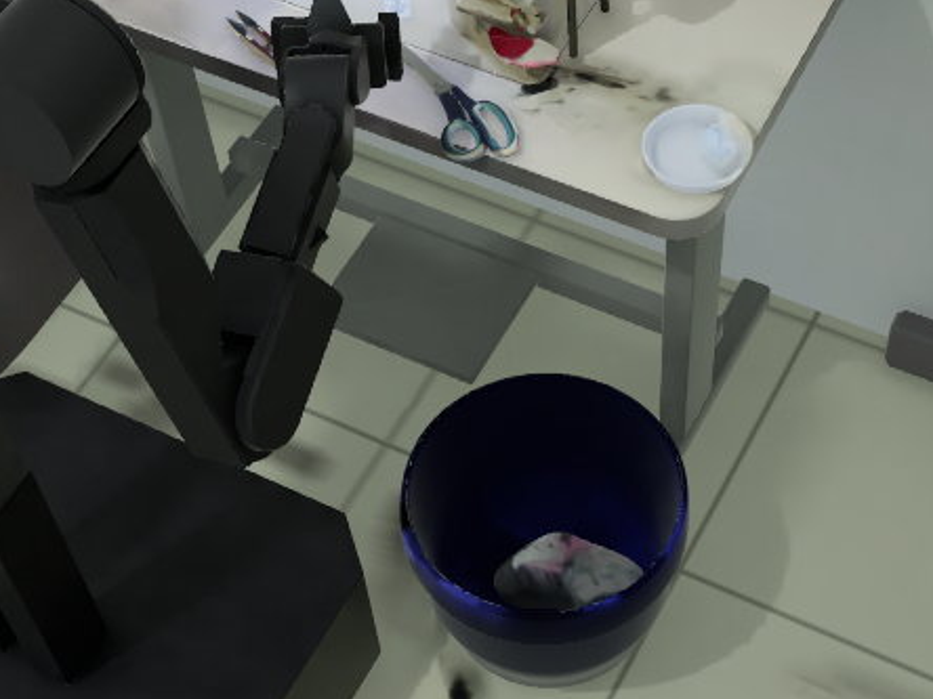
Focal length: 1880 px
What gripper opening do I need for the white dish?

0.1m.

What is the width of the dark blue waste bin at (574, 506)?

0.3m.

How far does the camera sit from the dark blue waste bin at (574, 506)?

2.5m.

